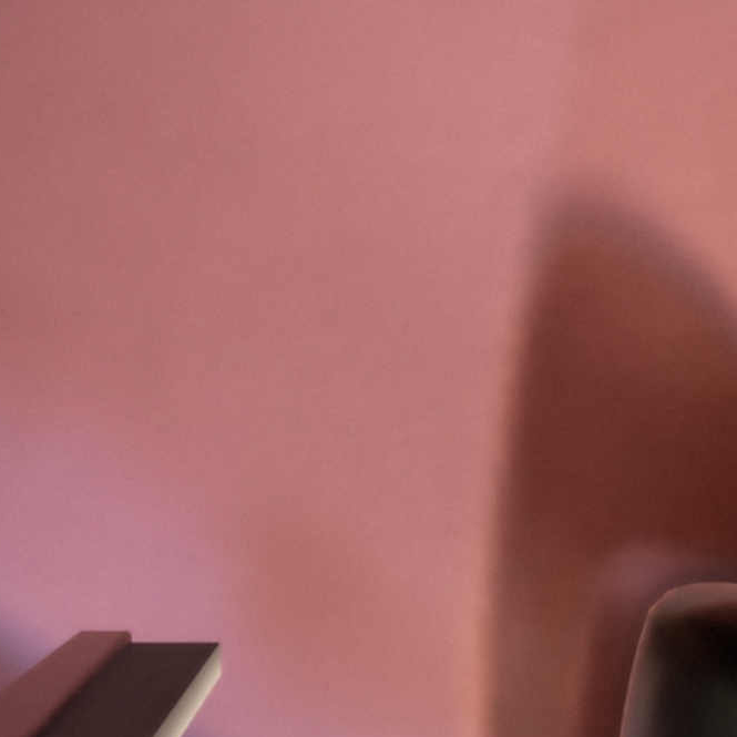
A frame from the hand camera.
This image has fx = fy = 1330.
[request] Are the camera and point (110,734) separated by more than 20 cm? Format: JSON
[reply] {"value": false}
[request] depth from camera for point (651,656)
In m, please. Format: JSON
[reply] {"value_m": 0.157}
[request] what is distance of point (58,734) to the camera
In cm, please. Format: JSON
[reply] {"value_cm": 9.0}
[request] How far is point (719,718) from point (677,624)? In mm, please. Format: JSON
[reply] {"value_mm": 12}
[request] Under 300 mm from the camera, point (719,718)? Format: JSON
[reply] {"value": true}
